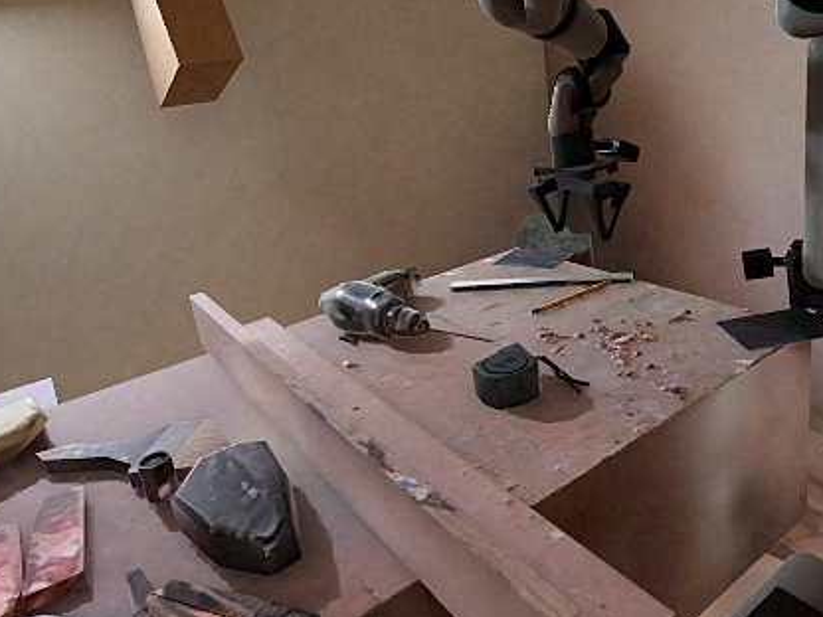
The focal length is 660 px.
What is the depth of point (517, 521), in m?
0.549
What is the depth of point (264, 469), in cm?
61.3
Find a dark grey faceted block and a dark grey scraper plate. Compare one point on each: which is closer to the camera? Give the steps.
Dark grey faceted block: at (228, 528), depth: about 54.1 cm
Dark grey scraper plate: at (752, 337), depth: about 83.9 cm
Depths: 54.1 < 83.9
Answer: dark grey faceted block
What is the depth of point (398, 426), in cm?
71.1
